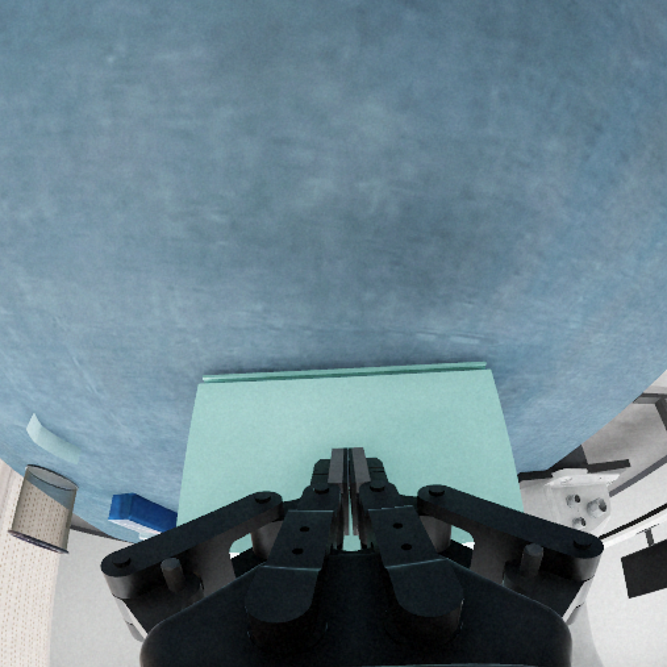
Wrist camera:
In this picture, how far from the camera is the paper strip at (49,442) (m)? 0.260
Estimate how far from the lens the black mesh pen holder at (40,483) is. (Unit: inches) 12.7
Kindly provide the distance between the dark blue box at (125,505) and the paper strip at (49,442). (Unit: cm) 15.8
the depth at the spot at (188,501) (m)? 0.152
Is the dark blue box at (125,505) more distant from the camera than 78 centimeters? nope
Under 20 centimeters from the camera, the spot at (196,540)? yep
